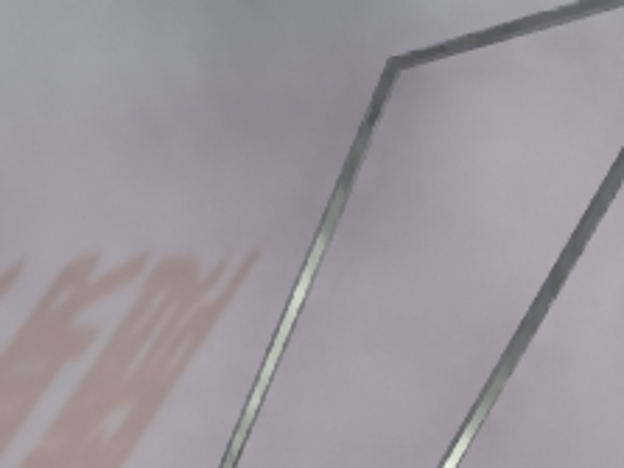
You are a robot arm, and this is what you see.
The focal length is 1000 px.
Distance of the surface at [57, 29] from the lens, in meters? Approx. 0.193 meters
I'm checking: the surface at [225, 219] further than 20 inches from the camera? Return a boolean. False
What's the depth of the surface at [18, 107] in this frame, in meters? Approx. 0.192 meters
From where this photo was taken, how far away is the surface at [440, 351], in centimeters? Approx. 19.1 centimeters
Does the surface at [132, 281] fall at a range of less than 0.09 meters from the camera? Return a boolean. False
